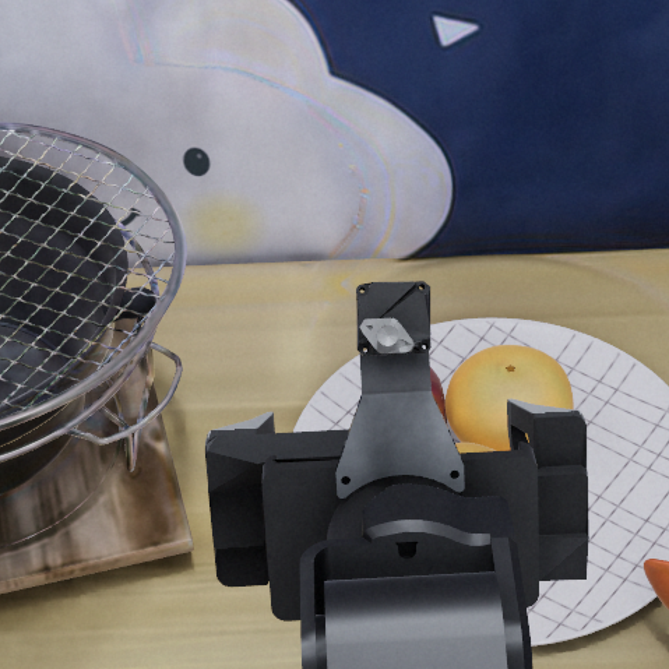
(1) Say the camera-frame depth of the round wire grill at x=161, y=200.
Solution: It's about 1010 mm away.
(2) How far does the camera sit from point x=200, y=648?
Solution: The camera is 1001 mm from point x=200, y=648.
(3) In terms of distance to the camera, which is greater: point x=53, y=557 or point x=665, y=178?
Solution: Point x=665, y=178 sits farther back.
